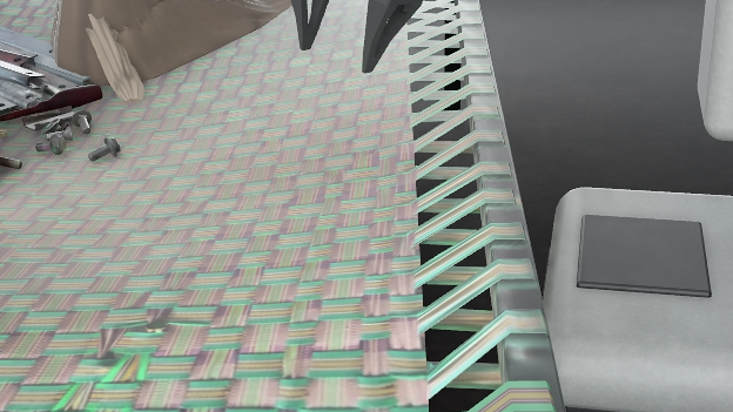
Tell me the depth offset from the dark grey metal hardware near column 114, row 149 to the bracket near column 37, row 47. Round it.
Around 0.3 metres deeper.
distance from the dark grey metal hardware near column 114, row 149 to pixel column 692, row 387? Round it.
Estimated: 0.7 metres.
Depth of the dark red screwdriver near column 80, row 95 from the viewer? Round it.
1.5 metres or so.
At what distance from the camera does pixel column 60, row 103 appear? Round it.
Maybe 1.5 metres.
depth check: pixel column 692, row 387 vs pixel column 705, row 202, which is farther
Pixel column 705, row 202, by depth.
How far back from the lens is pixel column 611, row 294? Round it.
Close to 1.3 metres.
